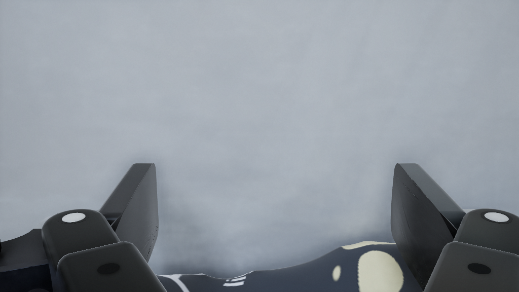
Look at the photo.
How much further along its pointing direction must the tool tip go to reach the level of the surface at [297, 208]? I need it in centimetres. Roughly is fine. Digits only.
2

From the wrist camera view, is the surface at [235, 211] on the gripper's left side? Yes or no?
Yes

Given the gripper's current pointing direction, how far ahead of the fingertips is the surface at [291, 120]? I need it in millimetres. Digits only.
6

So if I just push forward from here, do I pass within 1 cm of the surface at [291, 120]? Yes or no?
No

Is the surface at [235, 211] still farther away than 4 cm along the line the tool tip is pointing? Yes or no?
No

